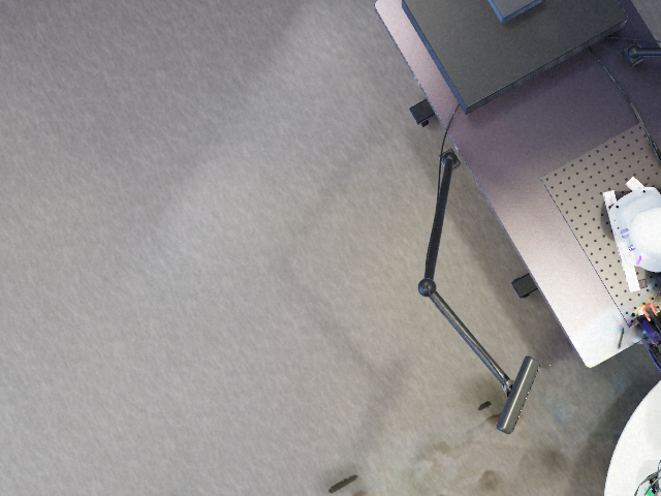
**Please identify which of the point at <327, 10> and the point at <594, 127> is nearest the camera. Answer in JSON.**
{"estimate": "point at <594, 127>"}

**What's the z-distance of the point at <192, 228> from the camera, in feet? Answer in JSON.**
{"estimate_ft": 13}

**Give me the range from the camera to the point at <552, 178>. [feet] Answer in JSON.**
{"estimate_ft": 10}

**Looking at this photo, would you say the point at <607, 382> is nearer to the camera than the point at <642, 85>? Answer in JSON.**
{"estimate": false}

**How much distance separates the camera from the point at <259, 96>, in feet? Answer in JSON.**
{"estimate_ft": 13}

**how far is the point at <327, 10> from the point at <552, 178> in real life
[feet] Answer in JSON.**
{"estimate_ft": 4}

